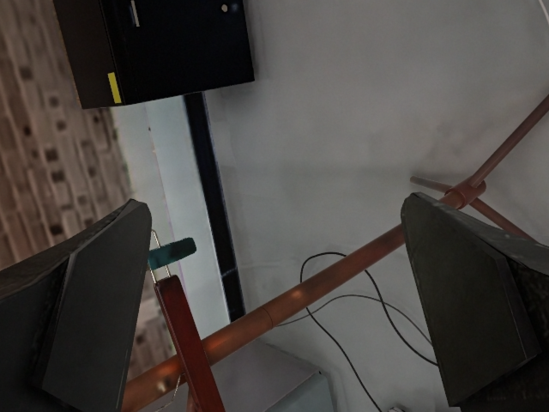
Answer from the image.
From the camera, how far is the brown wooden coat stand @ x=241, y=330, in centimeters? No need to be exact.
53 centimeters.
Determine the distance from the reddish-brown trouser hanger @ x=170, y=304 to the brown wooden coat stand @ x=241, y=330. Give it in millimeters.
104 millimeters.
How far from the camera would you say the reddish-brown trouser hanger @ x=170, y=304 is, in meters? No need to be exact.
0.47 meters.
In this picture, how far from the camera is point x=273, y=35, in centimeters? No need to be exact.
136 centimeters.
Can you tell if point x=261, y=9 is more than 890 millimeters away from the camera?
Yep.
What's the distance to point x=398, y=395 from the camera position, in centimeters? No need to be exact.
145 centimeters.
